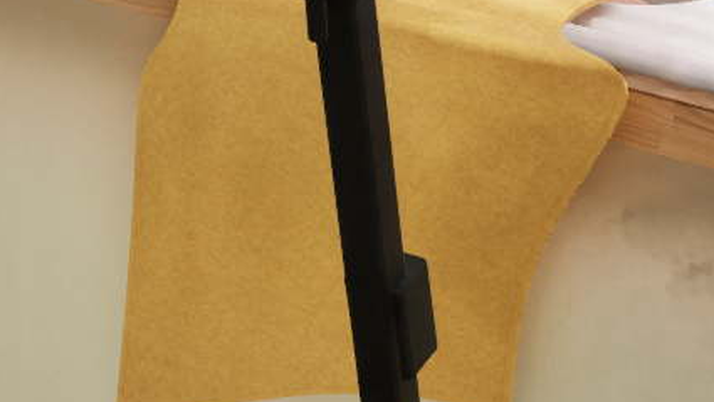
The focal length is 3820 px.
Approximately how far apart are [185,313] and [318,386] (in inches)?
3.05

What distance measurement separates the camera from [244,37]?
1.816 m

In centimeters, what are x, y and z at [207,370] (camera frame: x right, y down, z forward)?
(-7.4, 8.4, 188.1)

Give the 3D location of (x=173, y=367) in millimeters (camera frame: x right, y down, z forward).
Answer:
(-91, 82, 1889)

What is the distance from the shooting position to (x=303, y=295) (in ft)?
6.057

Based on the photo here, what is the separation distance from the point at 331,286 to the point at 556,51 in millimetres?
177

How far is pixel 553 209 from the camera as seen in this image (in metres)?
1.765

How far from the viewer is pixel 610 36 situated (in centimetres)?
177.2

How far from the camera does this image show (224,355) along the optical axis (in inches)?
73.81

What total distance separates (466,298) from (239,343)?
0.420 feet

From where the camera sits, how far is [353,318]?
5.250ft

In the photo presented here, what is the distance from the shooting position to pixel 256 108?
182.2 centimetres

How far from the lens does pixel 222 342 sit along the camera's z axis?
6.145ft

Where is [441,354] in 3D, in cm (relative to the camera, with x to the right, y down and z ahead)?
(4.0, 7.3, 182.3)

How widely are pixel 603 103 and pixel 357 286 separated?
7.68 inches

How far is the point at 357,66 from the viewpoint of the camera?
1.513 metres
